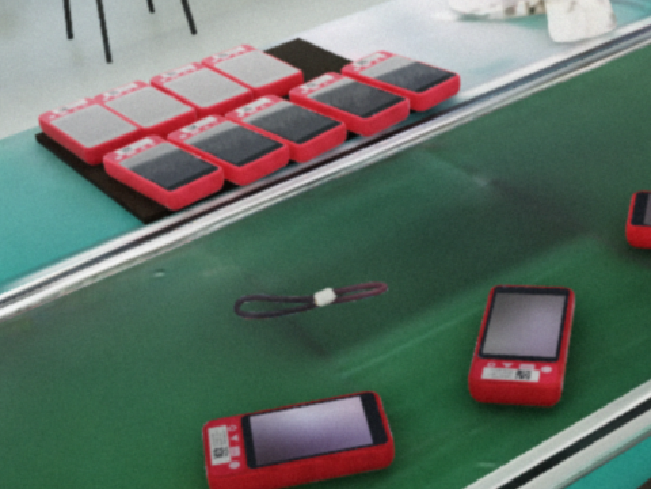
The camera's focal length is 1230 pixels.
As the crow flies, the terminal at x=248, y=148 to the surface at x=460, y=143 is 202 millimetres.
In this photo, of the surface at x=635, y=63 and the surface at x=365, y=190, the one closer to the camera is the surface at x=365, y=190.
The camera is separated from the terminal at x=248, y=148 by 1151 millimetres.
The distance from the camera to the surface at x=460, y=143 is 1178 millimetres.
